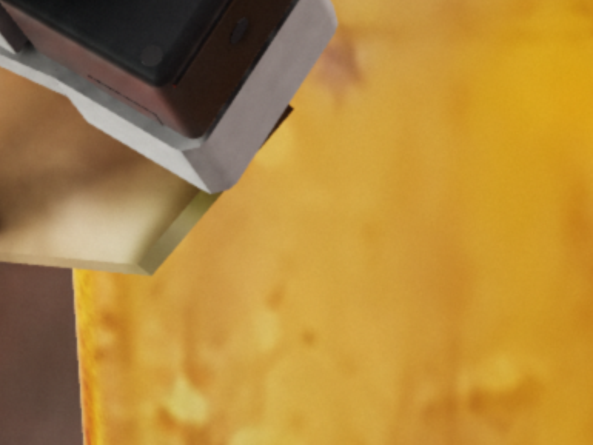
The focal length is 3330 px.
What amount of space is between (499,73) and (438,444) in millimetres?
96

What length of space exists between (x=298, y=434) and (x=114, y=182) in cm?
26.1

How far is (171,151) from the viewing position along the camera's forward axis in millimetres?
460

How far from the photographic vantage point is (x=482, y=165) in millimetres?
767

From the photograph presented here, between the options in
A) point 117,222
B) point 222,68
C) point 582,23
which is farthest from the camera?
point 582,23

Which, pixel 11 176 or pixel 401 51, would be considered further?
pixel 401 51

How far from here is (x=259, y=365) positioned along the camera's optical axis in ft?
2.632

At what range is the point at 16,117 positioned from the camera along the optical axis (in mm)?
574

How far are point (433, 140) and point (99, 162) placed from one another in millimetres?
220

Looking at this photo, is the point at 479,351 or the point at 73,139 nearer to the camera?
the point at 73,139

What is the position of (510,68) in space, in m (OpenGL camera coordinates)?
(0.049, 0.035, -0.757)

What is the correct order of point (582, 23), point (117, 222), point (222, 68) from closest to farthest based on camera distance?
point (222, 68) → point (117, 222) → point (582, 23)

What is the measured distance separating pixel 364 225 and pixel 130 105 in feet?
1.069

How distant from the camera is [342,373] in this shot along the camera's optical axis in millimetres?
796

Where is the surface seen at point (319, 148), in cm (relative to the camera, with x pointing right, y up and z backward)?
(0.5, 1.7, -77.7)

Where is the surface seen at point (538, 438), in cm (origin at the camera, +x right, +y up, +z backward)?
(5.7, -5.1, -78.9)

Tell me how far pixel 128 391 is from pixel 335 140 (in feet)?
0.298

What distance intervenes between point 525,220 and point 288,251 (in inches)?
2.30

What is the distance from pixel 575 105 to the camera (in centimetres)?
75.7

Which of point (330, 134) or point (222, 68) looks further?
point (330, 134)

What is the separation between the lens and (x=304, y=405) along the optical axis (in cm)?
80.3

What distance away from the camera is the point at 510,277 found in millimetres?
776

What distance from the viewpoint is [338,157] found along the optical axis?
0.776 m
